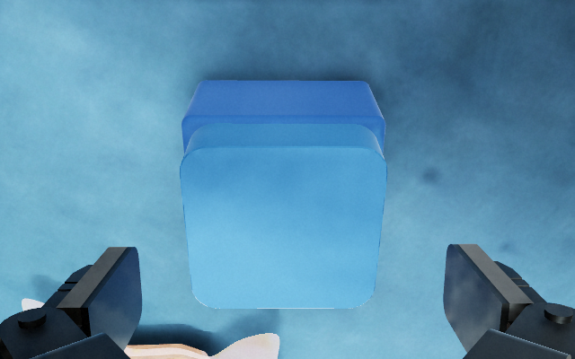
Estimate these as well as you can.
**Find the distance between point (408,102) and the blue block at (304,242). Use cm. Round it. Format: JSON**
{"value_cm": 7}

**Quick one: point (278,49) or point (192,310), which is farther out from the camera? Format: JSON**
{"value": "point (192,310)"}

**between the blue block at (304,242) and point (457,117) which is further from camera
Format: JSON**
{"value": "point (457,117)"}

**Quick check: how far is point (278,49) from point (542,261), in cm? Round it. Format: JSON**
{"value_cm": 15}

**Judging from the image, how far is point (192,310) from point (511,232), in cm? Round it. Format: JSON**
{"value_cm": 15}

**Tell me if point (542,261) is nearer to the camera than 56 centimetres. Format: JSON**
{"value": true}

**I need to know if point (160,51) is closer than 8.6 centimetres to the camera. Format: JSON**
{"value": false}

